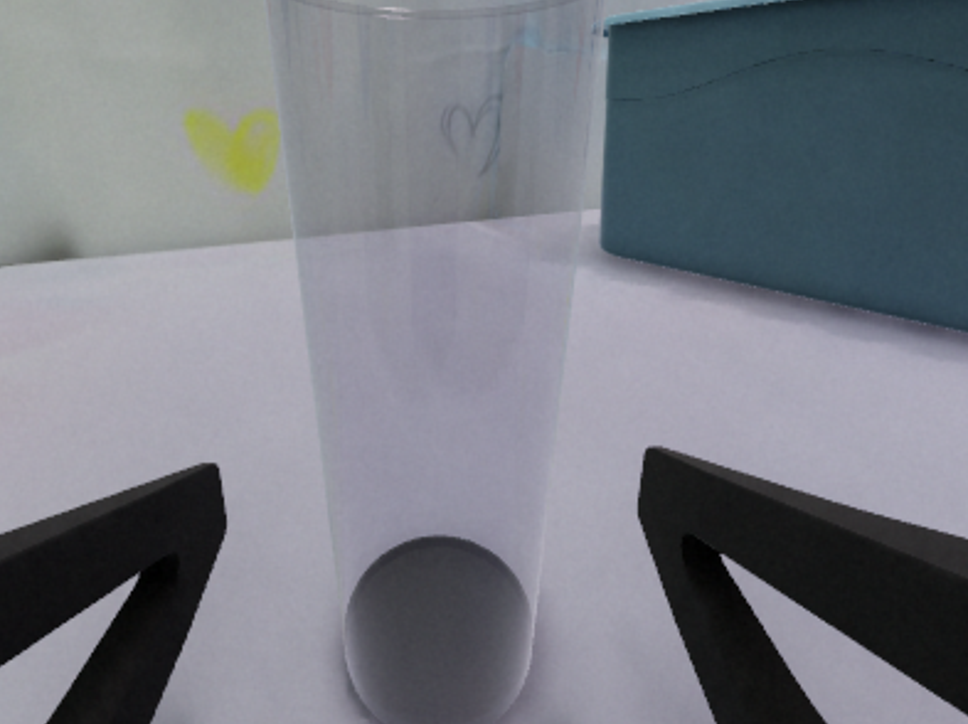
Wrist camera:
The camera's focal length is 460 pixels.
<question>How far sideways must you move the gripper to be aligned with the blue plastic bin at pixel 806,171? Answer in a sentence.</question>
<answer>With respect to the gripper tips, the lateral displacement of the blue plastic bin is 0.230 m right.</answer>
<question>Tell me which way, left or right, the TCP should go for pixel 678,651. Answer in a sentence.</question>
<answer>Horizontally, pixel 678,651 is offset from the gripper to the right.</answer>
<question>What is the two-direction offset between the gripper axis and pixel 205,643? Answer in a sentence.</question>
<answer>You point straight at pixel 205,643 after moving 0.055 m left and 0.055 m down.</answer>
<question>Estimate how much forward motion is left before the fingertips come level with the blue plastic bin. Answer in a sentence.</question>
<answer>For the fingertips to be even with the blue plastic bin, the arm must advance 0.230 m.</answer>
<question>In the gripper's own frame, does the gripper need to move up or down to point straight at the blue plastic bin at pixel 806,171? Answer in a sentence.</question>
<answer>To aim directly at the blue plastic bin at pixel 806,171, the end effector must shift, in its own frame, up.</answer>
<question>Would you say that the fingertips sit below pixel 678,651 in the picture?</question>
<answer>No.</answer>
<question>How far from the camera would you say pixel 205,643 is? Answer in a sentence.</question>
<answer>In camera coordinates, pixel 205,643 has a depth of 0.112 m.</answer>
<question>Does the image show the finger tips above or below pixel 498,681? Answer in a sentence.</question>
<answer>In the image, the finger tips are above pixel 498,681.</answer>
